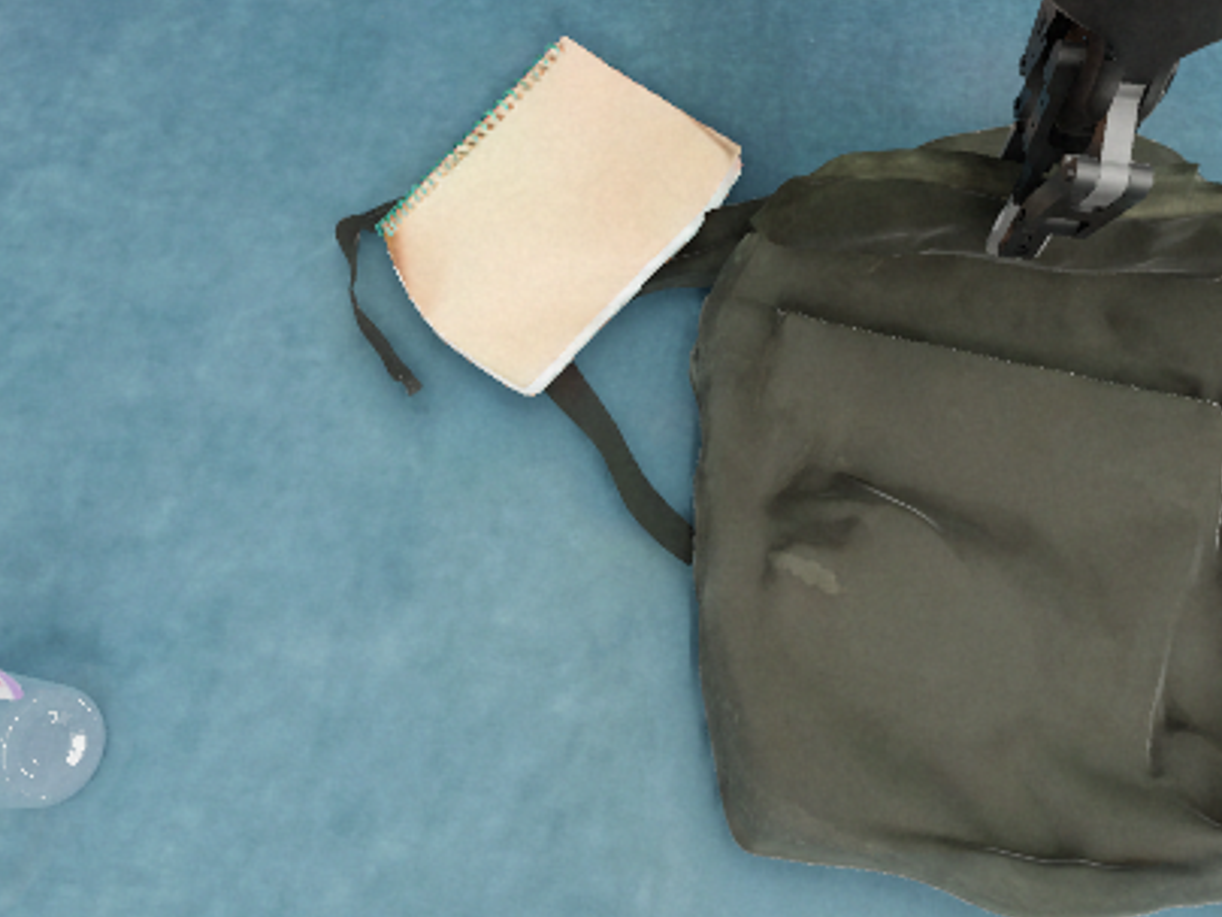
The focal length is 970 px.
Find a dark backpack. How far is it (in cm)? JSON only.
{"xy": [1054, 573], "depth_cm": 48.8}
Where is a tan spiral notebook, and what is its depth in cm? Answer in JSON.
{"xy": [545, 216], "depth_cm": 57.8}
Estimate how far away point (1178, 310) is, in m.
0.501
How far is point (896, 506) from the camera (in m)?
0.487
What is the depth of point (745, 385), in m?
0.514
